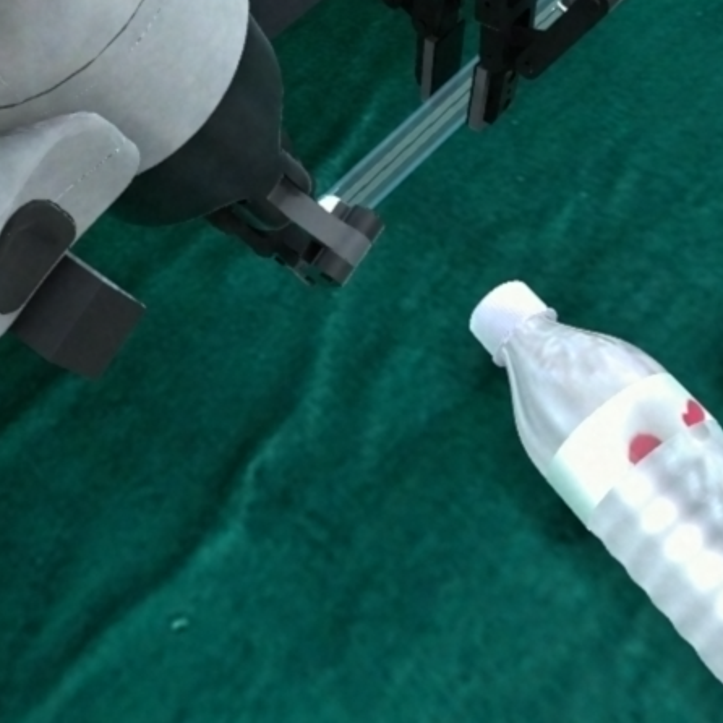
[request] Which is more close to camera, the point at <122, 85> or the point at <582, 47>?
[reply] the point at <122, 85>
[request] Work out how far the test tube at <430, 128> is from the camera's viewpoint. A rough figure will do.
[reply] 48 centimetres
[request] Depth of the point at <665, 213> from the viewer? A rough figure will do.
[reply] 57 centimetres
[request] How far away does the point at <307, 462> sit from the point where this was shot? A rough figure will do.
[reply] 48 centimetres
